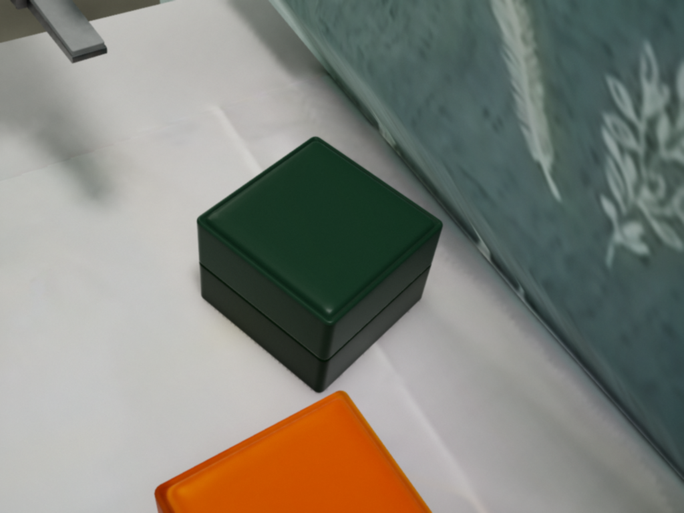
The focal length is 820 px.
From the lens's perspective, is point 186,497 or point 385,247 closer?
point 186,497

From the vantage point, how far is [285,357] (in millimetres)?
486

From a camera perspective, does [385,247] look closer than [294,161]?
Yes

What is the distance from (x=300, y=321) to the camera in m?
0.447

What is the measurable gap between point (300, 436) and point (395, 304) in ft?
0.443

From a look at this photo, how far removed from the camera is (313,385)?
0.482m

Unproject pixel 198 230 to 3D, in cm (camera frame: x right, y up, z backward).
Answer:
(-8.2, 1.5, -46.9)

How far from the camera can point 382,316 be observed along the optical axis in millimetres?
491

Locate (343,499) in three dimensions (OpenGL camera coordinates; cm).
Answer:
(0.0, -10.9, -36.8)

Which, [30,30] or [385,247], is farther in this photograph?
[30,30]

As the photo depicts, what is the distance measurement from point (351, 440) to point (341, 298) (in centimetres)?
8.2

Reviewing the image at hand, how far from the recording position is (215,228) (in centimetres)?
46.2

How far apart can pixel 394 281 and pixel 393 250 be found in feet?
0.064

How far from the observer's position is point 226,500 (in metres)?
0.362

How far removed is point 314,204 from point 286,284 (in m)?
0.059

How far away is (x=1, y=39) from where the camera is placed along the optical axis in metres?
1.799

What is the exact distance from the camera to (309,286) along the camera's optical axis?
440 mm
